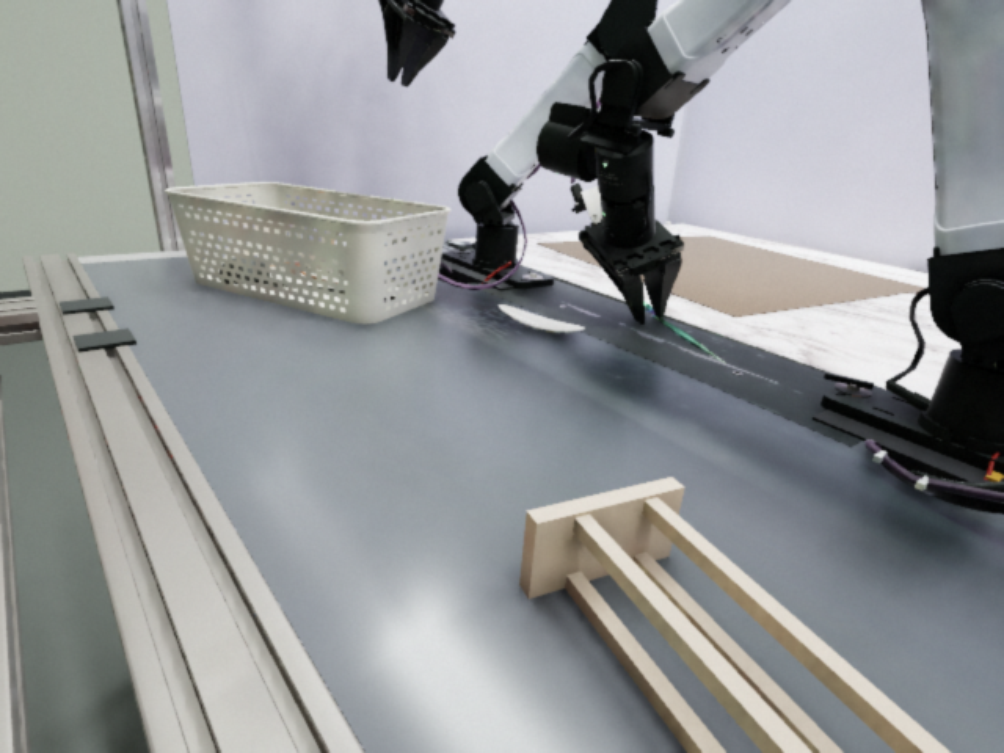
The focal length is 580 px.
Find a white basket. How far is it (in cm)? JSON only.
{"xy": [364, 240], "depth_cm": 57.9}
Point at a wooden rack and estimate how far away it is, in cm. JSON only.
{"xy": [584, 531], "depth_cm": 26.3}
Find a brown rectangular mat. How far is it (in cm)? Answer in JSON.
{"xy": [716, 284], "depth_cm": 89.3}
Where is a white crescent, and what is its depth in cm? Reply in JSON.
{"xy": [545, 322], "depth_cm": 64.2}
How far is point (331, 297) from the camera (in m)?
0.625
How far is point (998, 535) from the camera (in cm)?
35.0
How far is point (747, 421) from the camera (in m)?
0.471
